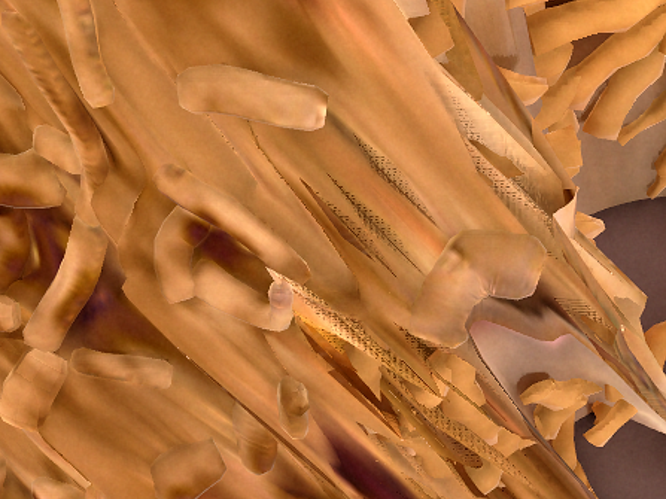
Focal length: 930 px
**Question:** camera to the light tan strip at 310,103 distance pls
**Answer:** Around 23.1 cm

**Question:** Which sits in front relative to the camera, the spot at 338,116 or the spot at 407,422?
**Answer:** The spot at 338,116

**Question:** When you look at this picture and think about how far things are from the camera, which would you say is nearer, the spot at 635,413 or the spot at 335,353?
**Answer:** The spot at 335,353

**Question:** Tell me how far into the scene the spot at 437,96 sits, measured from the camera.
**Answer:** Around 23.9 cm

